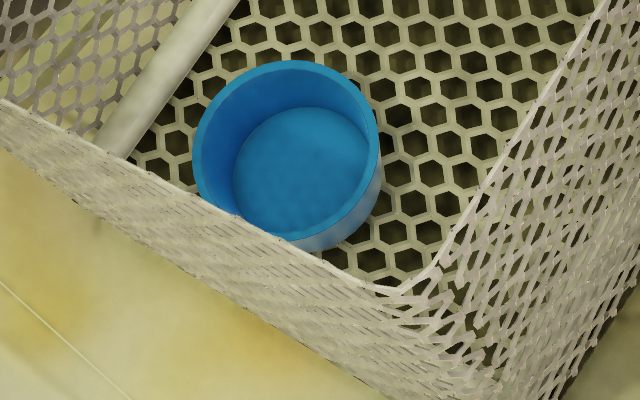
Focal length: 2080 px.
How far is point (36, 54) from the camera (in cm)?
138.2
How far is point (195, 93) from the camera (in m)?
1.335
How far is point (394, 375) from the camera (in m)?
1.115
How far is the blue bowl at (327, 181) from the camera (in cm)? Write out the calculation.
Physical size: about 11.7 cm
Edge pixels: (209, 104), (379, 191)
Size in pixels = sqrt((379 - 209)^2 + (191 - 104)^2) = 191 px
Distance = focal length * physical size / size in pixels = 2080 * 11.7 / 191 = 127.4 cm
